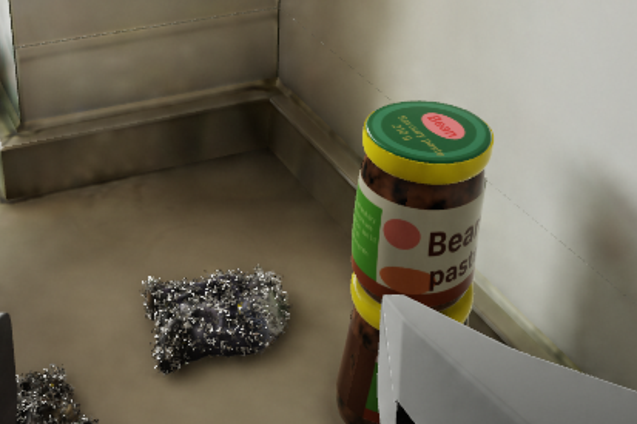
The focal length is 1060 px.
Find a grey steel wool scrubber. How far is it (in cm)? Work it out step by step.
Pixel: (204, 315)
Opposite edges: (159, 326), (288, 304)
Apparent size = √((288 − 159)² + (326 − 304)²) = 131 px
Real size ≈ 8.5 cm
Distance = focal length × real size / apparent size = 1060 × 8.5 / 131 = 68.8 cm
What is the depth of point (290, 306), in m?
0.694
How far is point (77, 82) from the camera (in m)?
0.810
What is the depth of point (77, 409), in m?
0.585
